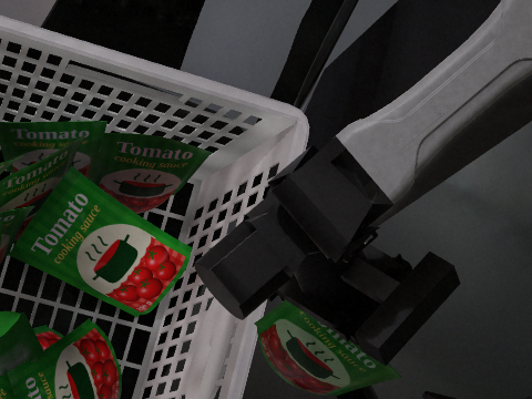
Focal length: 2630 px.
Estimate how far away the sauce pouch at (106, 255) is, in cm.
285.6
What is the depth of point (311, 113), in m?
3.003
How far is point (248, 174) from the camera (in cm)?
264.8
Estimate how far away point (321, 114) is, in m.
2.972
